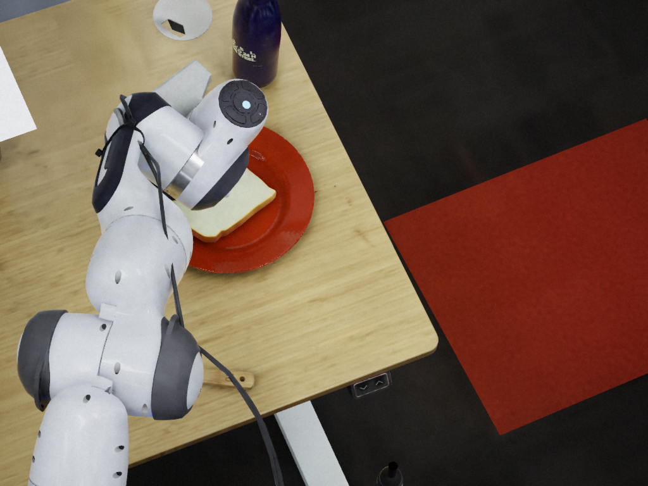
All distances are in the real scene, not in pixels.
Operator: how far is it the spot at (638, 455) to the spot at (462, 436)
Robot: About 0.3 metres
Operator: The spot at (171, 345) or the spot at (462, 436): which one is nearer the camera?
Robot: The spot at (171, 345)
Operator: Depth reading at the spot at (364, 233)?
Robot: About 2.8 metres
